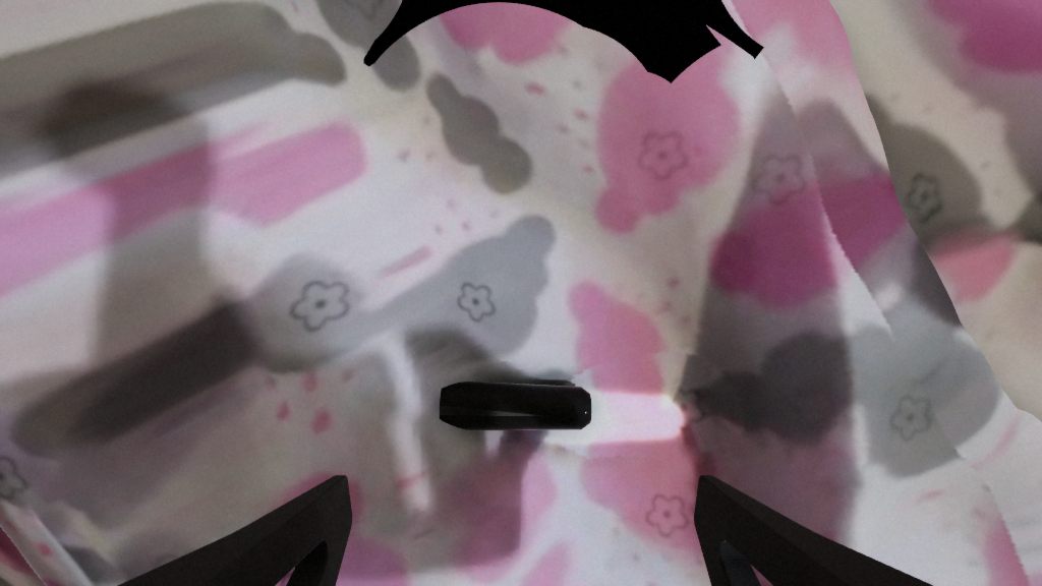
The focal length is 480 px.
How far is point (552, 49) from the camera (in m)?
0.141
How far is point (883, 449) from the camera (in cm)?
15.0
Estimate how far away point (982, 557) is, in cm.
16.5
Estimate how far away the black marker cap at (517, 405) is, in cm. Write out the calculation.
True size ≈ 5.0 cm
Opposite edges: (439, 405), (591, 405)
Apparent size = 591 − 439 = 152 px
Depth = focal length × true size ÷ apparent size = 480 × 5.0 ÷ 152 = 15.8 cm
